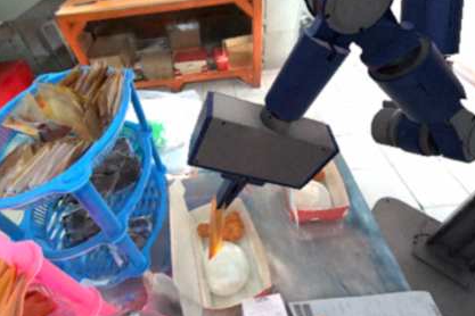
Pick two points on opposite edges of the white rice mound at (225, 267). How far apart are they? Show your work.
Real size ≈ 8.7 cm
Edges: (202, 273), (248, 262)
Apparent size = √((248 − 202)² + (273 − 262)²) = 47 px
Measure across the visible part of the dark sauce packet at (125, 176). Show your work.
Real size ≈ 8.1 cm
Edges: (116, 194), (138, 156)
Apparent size = √((138 − 116)² + (194 − 156)²) = 44 px
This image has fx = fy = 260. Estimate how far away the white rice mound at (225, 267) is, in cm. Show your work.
Depth = focal length × real size ÷ apparent size = 260 × 8.7 ÷ 47 = 48.1 cm
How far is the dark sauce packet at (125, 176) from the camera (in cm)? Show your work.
Depth = focal length × real size ÷ apparent size = 260 × 8.1 ÷ 44 = 47.9 cm
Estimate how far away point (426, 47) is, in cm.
24.9
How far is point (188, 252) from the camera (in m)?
0.448
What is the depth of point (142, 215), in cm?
59.2
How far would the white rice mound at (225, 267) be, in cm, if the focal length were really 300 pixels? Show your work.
Depth = focal length × real size ÷ apparent size = 300 × 8.7 ÷ 47 = 55.5 cm
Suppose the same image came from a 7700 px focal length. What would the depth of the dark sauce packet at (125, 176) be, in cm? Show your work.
Depth = focal length × real size ÷ apparent size = 7700 × 8.1 ÷ 44 = 1417.5 cm
